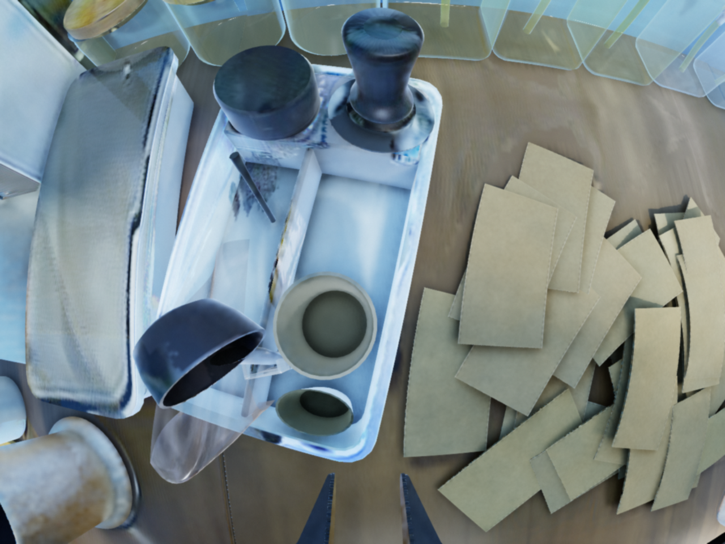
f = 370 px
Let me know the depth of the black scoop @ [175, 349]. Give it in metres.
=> 0.096
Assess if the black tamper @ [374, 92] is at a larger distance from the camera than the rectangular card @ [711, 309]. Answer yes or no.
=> no
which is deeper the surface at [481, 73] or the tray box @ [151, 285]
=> surface at [481, 73]
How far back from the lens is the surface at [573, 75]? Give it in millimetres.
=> 286
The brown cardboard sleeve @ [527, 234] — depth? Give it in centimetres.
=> 25.3
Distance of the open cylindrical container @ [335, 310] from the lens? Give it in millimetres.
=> 244
